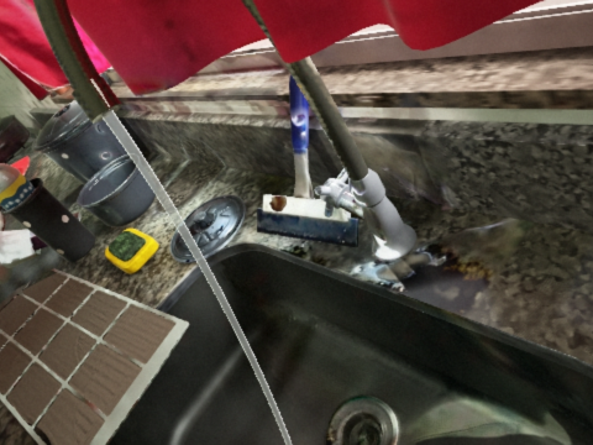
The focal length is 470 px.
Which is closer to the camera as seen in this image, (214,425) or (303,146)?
(303,146)

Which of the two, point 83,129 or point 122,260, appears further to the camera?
point 83,129

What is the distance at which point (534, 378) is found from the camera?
413mm

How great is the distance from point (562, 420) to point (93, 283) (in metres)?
0.653

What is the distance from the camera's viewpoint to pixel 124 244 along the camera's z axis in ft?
2.453

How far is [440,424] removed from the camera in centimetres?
52.6

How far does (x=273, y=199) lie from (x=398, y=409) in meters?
0.299

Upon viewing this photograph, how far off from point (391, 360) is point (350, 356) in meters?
0.061

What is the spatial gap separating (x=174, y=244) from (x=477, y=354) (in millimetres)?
451

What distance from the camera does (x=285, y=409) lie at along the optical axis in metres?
0.632

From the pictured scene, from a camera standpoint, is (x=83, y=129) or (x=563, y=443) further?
(x=83, y=129)

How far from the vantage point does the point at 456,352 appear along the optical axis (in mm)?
478

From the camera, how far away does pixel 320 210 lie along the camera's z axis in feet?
1.833

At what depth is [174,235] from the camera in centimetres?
72.5

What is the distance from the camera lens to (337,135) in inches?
16.17

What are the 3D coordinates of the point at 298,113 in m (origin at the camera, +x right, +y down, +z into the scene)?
(0.002, -0.128, 0.548)

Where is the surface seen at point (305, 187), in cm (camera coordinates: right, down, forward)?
(1.1, -4.3, 57.2)
